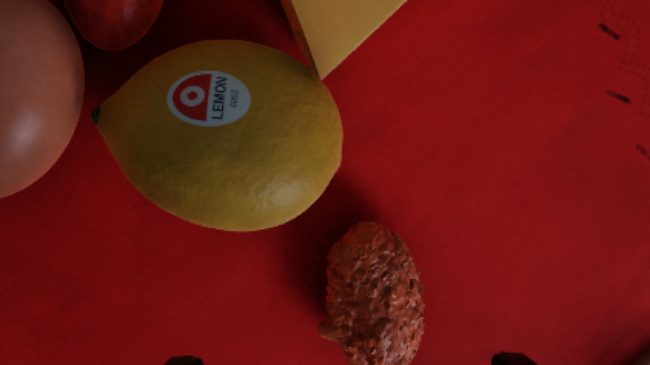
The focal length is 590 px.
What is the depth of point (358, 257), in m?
0.202
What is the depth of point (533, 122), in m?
0.222
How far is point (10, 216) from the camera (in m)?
0.191
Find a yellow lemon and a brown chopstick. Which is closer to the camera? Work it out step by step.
Yellow lemon: at (261, 157), depth ≈ 14.3 cm
Brown chopstick: at (649, 356), depth ≈ 29.3 cm
Comparison: 14.3 < 29.3
Answer: yellow lemon
